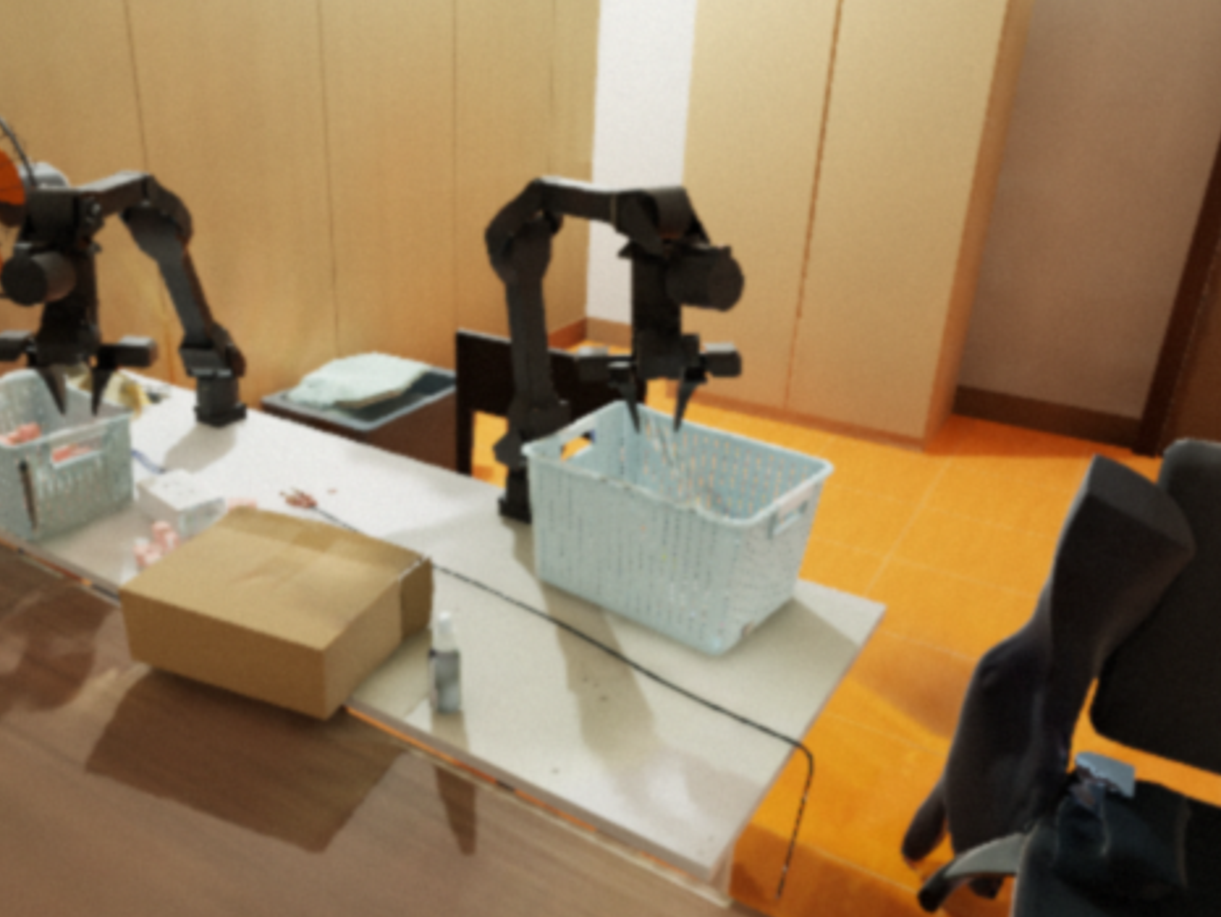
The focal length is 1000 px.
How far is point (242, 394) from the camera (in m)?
2.932
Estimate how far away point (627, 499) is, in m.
1.107
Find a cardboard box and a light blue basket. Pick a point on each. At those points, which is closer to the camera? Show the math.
Cardboard box: pixel (302, 640), depth ≈ 95.9 cm
Light blue basket: pixel (567, 499), depth ≈ 116.8 cm
Compare the depths: 95.9 < 116.8
Answer: cardboard box
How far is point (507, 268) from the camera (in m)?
1.278
